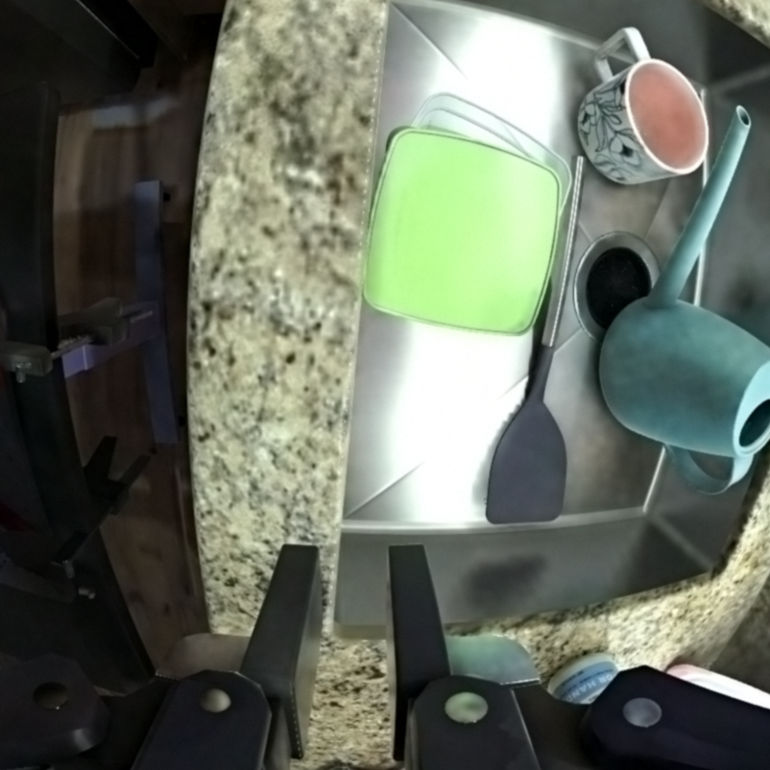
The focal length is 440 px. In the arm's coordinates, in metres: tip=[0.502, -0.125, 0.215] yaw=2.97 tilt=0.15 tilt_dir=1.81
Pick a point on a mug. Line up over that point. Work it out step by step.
Mug: at (621, 142)
Going straight down, the gripper lands at: (343, 378)
Offset right in the picture ≈ 0.225 m
Offset up in the picture ≈ 0.163 m
Picture right, in the arm's axes = (cos(yaw), sin(yaw)) = (cos(2.97), sin(2.97)) = (-0.985, 0.171)
Picture up, in the arm's axes = (-sin(yaw), cos(yaw)) = (-0.171, -0.985)
Move = offset right × picture right + offset up × picture up = 0.225 × (-0.985, 0.171) + 0.163 × (-0.171, -0.985) = (-0.249, -0.122) m
Target = tip + move = (0.502, -0.125) + (-0.249, -0.122) = (0.253, -0.247) m
Distance to move = √((-0.249)² + (-0.122)²) = 0.277 m
Already lined up (within 0.02 m)? 0.277 ≥ 0.02, so no
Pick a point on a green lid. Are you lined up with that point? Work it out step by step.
Green lid: at (447, 197)
Going straight down, the gripper lands at: (343, 378)
Offset right in the picture ≈ 0.059 m
Offset up in the picture ≈ 0.095 m
Picture right, in the arm's axes = (cos(yaw), sin(yaw)) = (cos(2.97), sin(2.97)) = (-0.985, 0.171)
Picture up, in the arm's axes = (-sin(yaw), cos(yaw)) = (-0.171, -0.985)
Move = offset right × picture right + offset up × picture up = 0.059 × (-0.985, 0.171) + 0.095 × (-0.171, -0.985) = (-0.074, -0.083) m
Target = tip + move = (0.502, -0.125) + (-0.074, -0.083) = (0.428, -0.208) m
Distance to move = √((-0.074)² + (-0.083)²) = 0.111 m
Lined up (within 0.02 m)? 0.111 ≥ 0.02, so no
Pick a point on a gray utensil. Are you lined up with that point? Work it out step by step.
Gray utensil: at (533, 468)
Going straight down, the gripper lands at: (343, 378)
Offset right in the picture ≈ 0.184 m
Offset up in the picture ≈ -0.139 m
Picture right, in the arm's axes = (cos(yaw), sin(yaw)) = (cos(2.97), sin(2.97)) = (-0.985, 0.171)
Picture up, in the arm's axes = (-sin(yaw), cos(yaw)) = (-0.171, -0.985)
Move = offset right × picture right + offset up × picture up = 0.184 × (-0.985, 0.171) + (-0.139) × (-0.171, -0.985) = (-0.157, 0.168) m
Target = tip + move = (0.502, -0.125) + (-0.157, 0.168) = (0.345, 0.043) m
Distance to move = √((-0.157)² + 0.168²) = 0.230 m
Lined up (within 0.02 m)? 0.230 ≥ 0.02, so no
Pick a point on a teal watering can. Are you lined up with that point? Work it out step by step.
Teal watering can: at (672, 370)
Going straight down, the gripper lands at: (343, 378)
Offset right in the picture ≈ 0.264 m
Offset up in the picture ≈ -0.020 m
Picture right, in the arm's axes = (cos(yaw), sin(yaw)) = (cos(2.97), sin(2.97)) = (-0.985, 0.171)
Picture up, in the arm's axes = (-sin(yaw), cos(yaw)) = (-0.171, -0.985)
Move = offset right × picture right + offset up × picture up = 0.264 × (-0.985, 0.171) + (-0.020) × (-0.171, -0.985) = (-0.257, 0.065) m
Target = tip + move = (0.502, -0.125) + (-0.257, 0.065) = (0.245, -0.060) m
Distance to move = √((-0.257)² + 0.065²) = 0.265 m
Lined up (within 0.02 m)? 0.265 ≥ 0.02, so no
